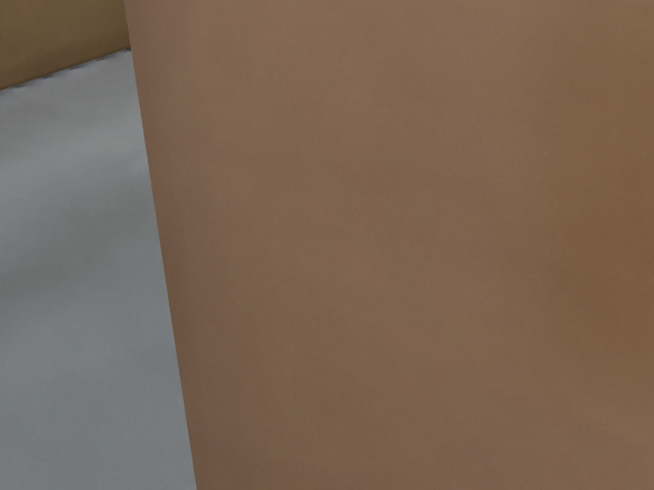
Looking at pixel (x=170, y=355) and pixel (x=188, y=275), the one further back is pixel (x=170, y=355).
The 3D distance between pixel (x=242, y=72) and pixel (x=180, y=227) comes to 6.4 centimetres.
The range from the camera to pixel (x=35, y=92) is 93.9 centimetres.
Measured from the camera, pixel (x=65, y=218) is 78.2 centimetres away.
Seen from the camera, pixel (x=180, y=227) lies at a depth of 39.1 centimetres.
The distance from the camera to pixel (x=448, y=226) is 33.0 centimetres.
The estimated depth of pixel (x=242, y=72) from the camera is 34.6 centimetres.
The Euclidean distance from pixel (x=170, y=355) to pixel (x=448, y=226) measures 35.1 centimetres.
